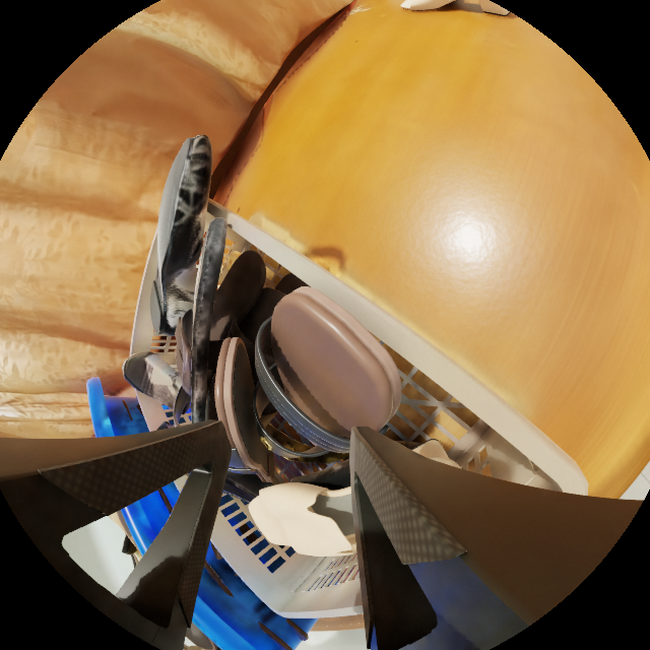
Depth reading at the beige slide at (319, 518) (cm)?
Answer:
Around 15.0 cm
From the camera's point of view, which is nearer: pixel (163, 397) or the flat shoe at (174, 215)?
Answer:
The flat shoe at (174, 215)
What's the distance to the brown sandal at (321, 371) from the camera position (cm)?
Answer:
Around 11.6 cm
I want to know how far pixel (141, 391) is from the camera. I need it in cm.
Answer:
Around 30.9 cm
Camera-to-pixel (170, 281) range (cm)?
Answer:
Around 20.2 cm
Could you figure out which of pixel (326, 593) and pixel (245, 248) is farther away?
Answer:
Pixel (245, 248)
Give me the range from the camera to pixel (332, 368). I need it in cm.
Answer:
Around 10.4 cm
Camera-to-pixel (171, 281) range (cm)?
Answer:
Around 20.2 cm
